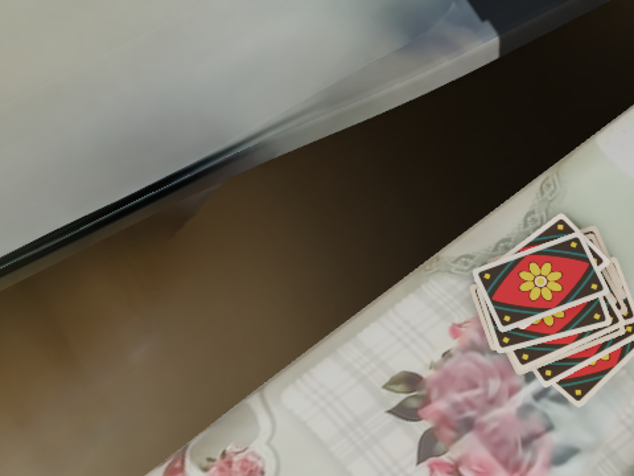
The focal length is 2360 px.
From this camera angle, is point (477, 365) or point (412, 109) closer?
point (477, 365)

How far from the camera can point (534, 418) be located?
1667 millimetres

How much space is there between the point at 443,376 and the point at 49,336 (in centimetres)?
100.1

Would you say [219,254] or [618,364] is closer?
[618,364]

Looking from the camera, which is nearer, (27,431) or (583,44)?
(27,431)

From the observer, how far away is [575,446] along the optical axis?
1657 mm

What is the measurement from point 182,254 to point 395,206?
0.245 metres

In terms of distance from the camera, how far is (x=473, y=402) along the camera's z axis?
1675 millimetres

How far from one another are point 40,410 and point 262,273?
290 mm

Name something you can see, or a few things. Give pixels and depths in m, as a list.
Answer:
- cards (575, 317): 1.694 m

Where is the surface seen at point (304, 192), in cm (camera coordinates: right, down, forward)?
(-1.4, -5.2, 268.0)

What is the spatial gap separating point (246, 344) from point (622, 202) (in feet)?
3.002

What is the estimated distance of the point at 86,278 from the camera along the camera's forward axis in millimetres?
2640

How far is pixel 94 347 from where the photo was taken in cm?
260.1

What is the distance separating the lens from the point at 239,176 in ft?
8.833

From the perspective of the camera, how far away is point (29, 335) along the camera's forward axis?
2.610 metres

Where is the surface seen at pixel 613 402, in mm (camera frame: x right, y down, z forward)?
(209, 116, 1671)

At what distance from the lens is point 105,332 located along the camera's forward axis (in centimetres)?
260.8
